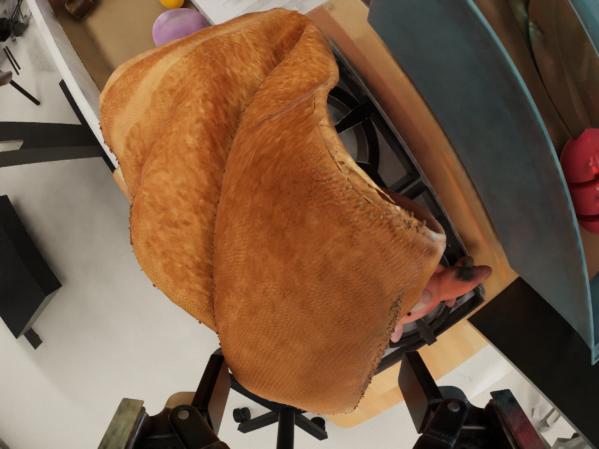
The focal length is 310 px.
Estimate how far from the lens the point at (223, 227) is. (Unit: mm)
About 112 millimetres.
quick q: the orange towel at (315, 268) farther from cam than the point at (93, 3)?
No.
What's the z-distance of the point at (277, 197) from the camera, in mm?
About 86 millimetres.
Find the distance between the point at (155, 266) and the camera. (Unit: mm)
About 124 millimetres.
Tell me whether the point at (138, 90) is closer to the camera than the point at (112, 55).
Yes.
